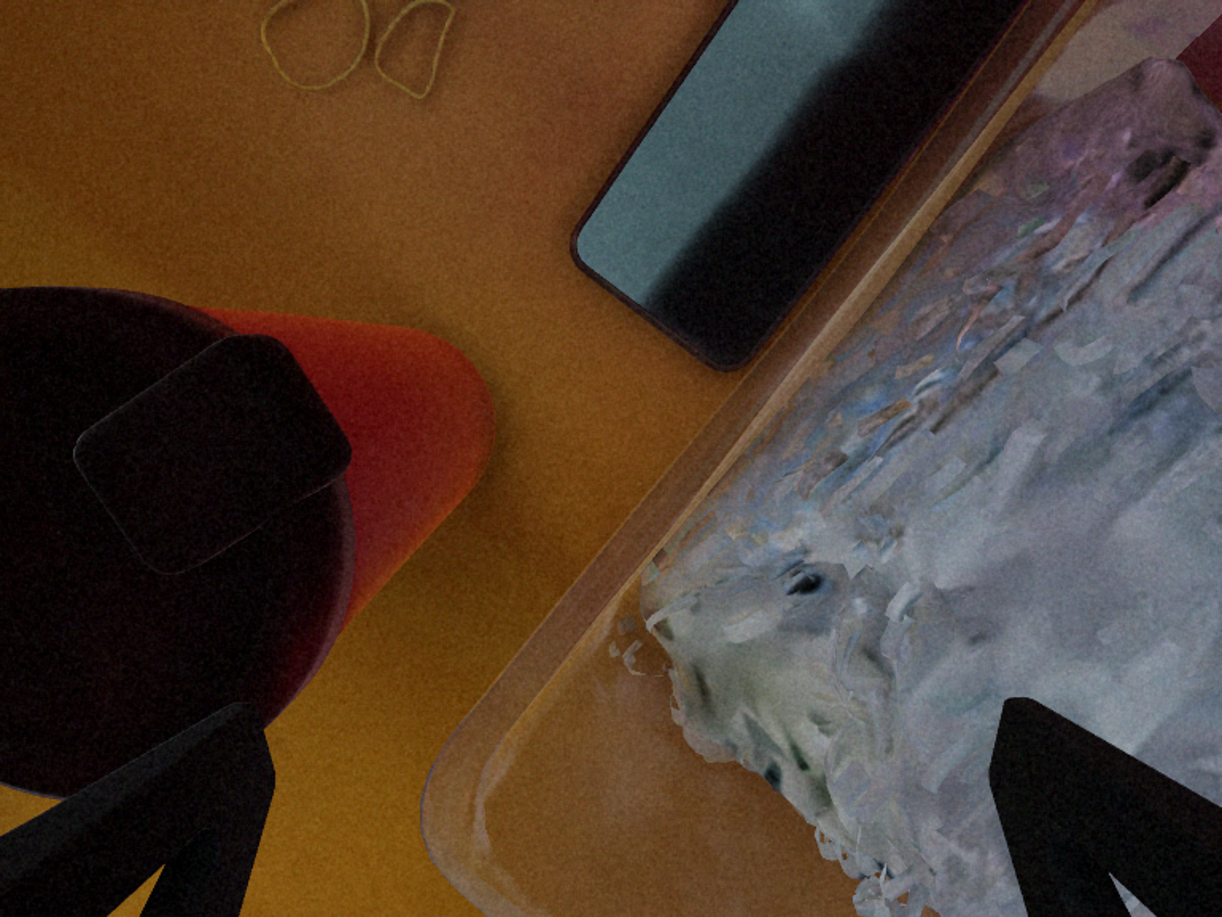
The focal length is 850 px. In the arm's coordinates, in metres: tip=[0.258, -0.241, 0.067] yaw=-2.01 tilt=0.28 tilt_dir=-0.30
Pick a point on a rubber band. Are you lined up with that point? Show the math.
Rubber band: pixel (366, 34)
Going straight down, the gripper lands at: (644, 566)
Error right in the image: about -0.097 m
Error up in the image: about 0.149 m
Image right, in the arm's axes = (cos(yaw), sin(yaw)) = (cos(-2.01), sin(-2.01)) = (-0.425, -0.905)
Image up, in the arm's axes = (-sin(yaw), cos(yaw)) = (0.905, -0.425)
Move = error right * image right + error up * image up = -0.097 * (-0.425, -0.905) + 0.149 * (0.905, -0.425) = (0.176, 0.024) m
Goal = tip + move = (0.258, -0.241) + (0.176, 0.024) = (0.434, -0.217) m
Length of the move = sqrt(0.176^2 + 0.024^2) = 0.178 m
Lined up (within 0.02 m)? 0.178 >= 0.02, so no
